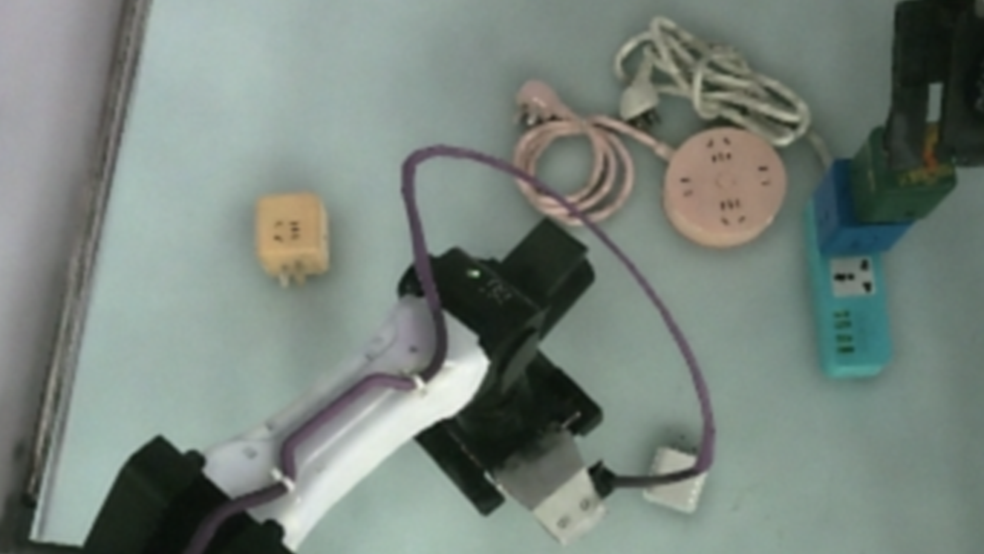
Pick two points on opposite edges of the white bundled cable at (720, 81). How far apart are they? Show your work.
Physical size ≈ 15.4 cm
Opposite edges: (615, 70), (790, 89)
Apparent size = √((790 - 615)² + (89 - 70)²) = 176 px
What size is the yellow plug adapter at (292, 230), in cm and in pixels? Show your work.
Physical size ≈ 7.1 cm
Opposite edges: (292, 194), (292, 274)
Apparent size = 274 - 194 = 80 px
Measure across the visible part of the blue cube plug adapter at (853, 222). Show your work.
Physical size ≈ 7.7 cm
Opposite edges: (814, 187), (884, 250)
Apparent size = √((884 - 814)² + (250 - 187)²) = 94 px
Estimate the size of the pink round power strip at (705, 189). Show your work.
Physical size ≈ 10.4 cm
Opposite edges: (661, 194), (784, 181)
Apparent size = √((784 - 661)² + (194 - 181)²) = 124 px
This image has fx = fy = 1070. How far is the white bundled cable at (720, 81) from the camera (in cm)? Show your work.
Depth = focal length · physical size / apparent size = 1070 · 15.4 / 176 = 93.6 cm
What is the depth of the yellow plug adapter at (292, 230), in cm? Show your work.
Depth = focal length · physical size / apparent size = 1070 · 7.1 / 80 = 95.0 cm
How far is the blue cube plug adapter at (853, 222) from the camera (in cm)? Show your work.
Depth = focal length · physical size / apparent size = 1070 · 7.7 / 94 = 87.6 cm
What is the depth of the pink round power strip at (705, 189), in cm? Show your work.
Depth = focal length · physical size / apparent size = 1070 · 10.4 / 124 = 89.7 cm
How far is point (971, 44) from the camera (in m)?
0.627
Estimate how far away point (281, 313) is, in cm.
98.7
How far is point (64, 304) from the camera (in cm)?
107.3
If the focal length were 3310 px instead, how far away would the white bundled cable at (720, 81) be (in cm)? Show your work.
Depth = focal length · physical size / apparent size = 3310 · 15.4 / 176 = 289.6 cm
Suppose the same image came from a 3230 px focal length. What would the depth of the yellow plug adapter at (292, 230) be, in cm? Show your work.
Depth = focal length · physical size / apparent size = 3230 · 7.1 / 80 = 286.7 cm
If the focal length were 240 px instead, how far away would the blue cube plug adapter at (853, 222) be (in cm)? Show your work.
Depth = focal length · physical size / apparent size = 240 · 7.7 / 94 = 19.7 cm
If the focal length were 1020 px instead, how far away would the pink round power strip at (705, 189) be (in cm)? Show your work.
Depth = focal length · physical size / apparent size = 1020 · 10.4 / 124 = 85.5 cm
